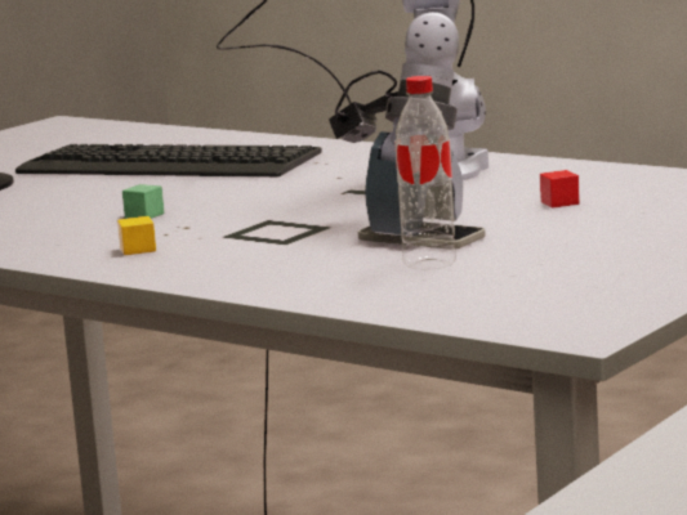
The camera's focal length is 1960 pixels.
1. How far is the keyboard at <96, 159> from where the picture was taken?
Depth: 3.04 m.
2. Judging from the image, how far is point <596, 447> from the keyboard at <96, 159>?
It comes to 1.22 m.
3. Could you estimate how far the clear plastic bottle at <433, 151> is from the camera?
The camera is 2.28 m from the clear plastic bottle at <433, 151>.
4. In the actual world, the clear plastic bottle at <433, 151> is how far from the yellow cube at <143, 234>?
I'd say 0.42 m.
5. Give me the range from the camera to the green cube at <139, 193>.
2.66 m or so.
6. How distant is the green cube at <139, 193> from the red cube at <566, 182>?
It's about 0.57 m.
